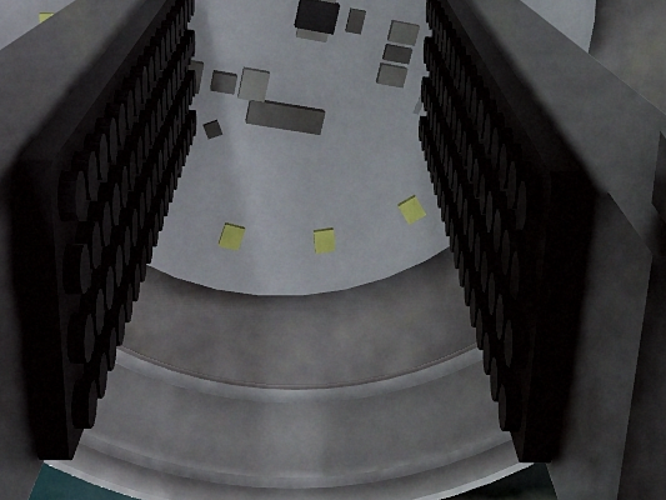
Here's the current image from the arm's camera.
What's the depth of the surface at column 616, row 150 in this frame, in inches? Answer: 2.7in
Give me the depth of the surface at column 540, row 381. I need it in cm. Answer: 7.1cm
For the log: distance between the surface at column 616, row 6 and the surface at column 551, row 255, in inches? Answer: 3.5in
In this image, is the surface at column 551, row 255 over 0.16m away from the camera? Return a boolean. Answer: false
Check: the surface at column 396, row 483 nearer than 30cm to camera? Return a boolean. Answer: true
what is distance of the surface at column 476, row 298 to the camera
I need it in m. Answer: 0.089m
